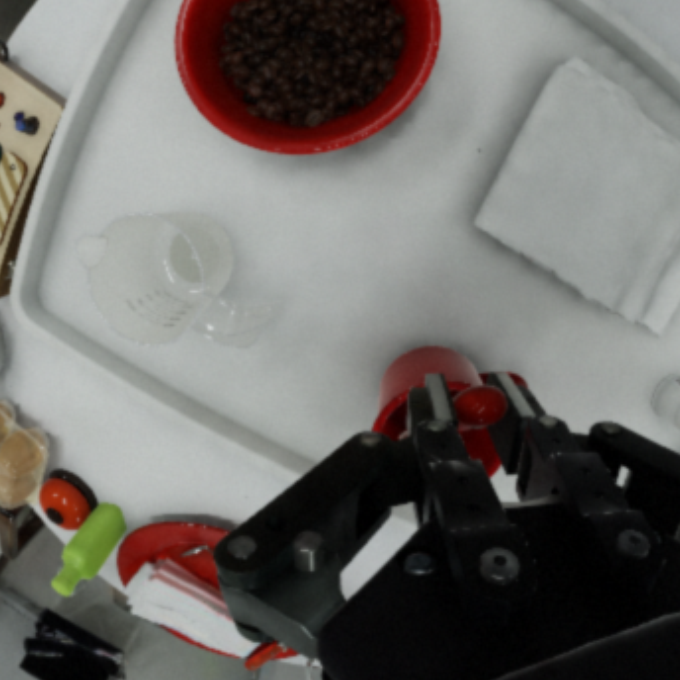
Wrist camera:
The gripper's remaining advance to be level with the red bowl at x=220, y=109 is 123 millimeters.
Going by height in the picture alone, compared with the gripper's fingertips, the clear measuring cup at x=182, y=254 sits higher.
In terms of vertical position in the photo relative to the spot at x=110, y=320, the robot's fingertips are further down.
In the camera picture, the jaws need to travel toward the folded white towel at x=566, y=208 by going up.
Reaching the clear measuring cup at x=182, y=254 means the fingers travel 179 millimeters left, 29 millimeters up and 173 millimeters forward.
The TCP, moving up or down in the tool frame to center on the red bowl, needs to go 126 millimeters up.
